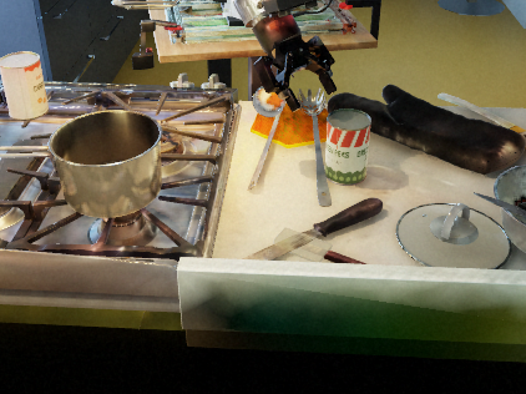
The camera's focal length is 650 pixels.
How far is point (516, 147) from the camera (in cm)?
118.1
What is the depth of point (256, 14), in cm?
109.7
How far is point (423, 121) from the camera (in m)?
1.254
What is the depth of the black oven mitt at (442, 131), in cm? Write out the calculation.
Physical size ≈ 37.2 cm
Endpoints: (336, 94), (518, 158)
Apparent size = √((518 − 336)² + (158 − 94)²) = 193 px
Depth = focal length × physical size ÷ apparent size = 650 × 37.2 ÷ 193 = 125.3 cm
